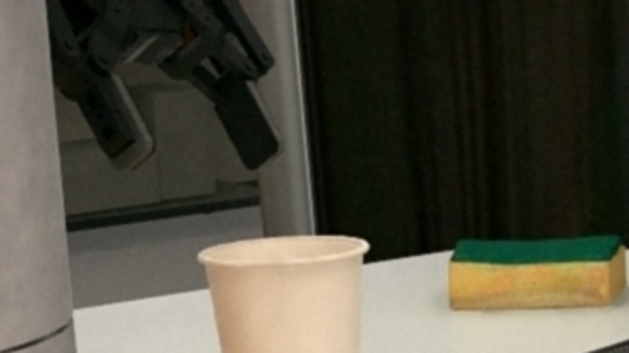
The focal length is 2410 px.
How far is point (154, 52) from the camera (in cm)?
110.1
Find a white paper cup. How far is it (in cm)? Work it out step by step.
Location: (296, 342)
Edges: (220, 347), (359, 347)
Size in the image = 359 - 220 = 139 px
True size ~ 6.0 cm
Depth = focal length * true size / size in the image = 2410 * 6.0 / 139 = 104.0 cm
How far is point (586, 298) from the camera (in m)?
1.36
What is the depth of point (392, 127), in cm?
208.3
